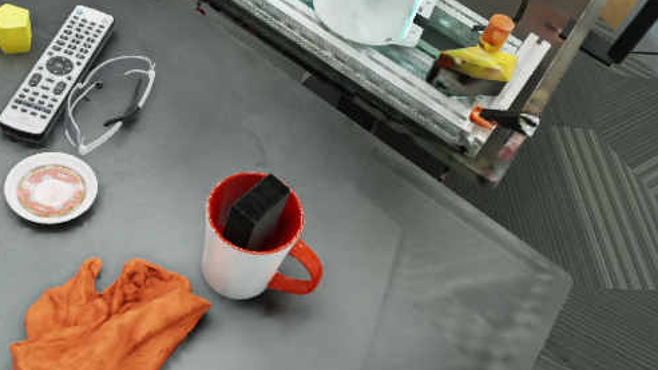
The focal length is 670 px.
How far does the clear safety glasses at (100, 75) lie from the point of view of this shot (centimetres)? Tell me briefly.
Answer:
Roughly 79.1 cm from the viewpoint.
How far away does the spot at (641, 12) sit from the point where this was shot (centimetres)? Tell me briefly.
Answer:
106.6 cm or so.
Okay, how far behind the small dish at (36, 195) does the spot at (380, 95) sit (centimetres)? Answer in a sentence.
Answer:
The spot at (380, 95) is 25.6 cm farther back.
